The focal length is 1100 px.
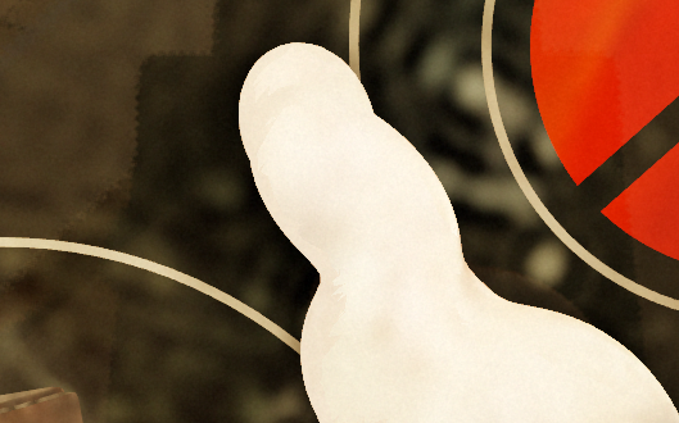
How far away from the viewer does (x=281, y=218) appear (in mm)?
110

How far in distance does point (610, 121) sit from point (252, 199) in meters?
0.041

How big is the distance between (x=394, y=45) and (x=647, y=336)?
44 millimetres

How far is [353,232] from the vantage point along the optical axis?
10.6 cm

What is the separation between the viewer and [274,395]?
0.127 m

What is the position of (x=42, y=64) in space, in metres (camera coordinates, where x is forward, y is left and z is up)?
(0.124, 0.034, 0.017)

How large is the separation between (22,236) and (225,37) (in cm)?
3.3

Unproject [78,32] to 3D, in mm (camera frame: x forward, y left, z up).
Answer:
(124, 30, 20)

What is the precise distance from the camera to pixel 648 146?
0.124 meters

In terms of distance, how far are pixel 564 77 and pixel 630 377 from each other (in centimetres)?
3.6

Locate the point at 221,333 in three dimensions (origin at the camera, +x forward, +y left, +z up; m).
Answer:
(0.127, 0.014, -0.014)

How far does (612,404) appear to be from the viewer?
10.2 centimetres

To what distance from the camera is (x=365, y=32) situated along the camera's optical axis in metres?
0.124

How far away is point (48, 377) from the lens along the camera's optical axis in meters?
0.127

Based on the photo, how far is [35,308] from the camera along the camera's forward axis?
12.7 centimetres

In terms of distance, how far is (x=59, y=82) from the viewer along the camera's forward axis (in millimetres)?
124

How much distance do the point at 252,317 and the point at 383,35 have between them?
0.116 ft

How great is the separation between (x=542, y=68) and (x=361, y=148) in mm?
29
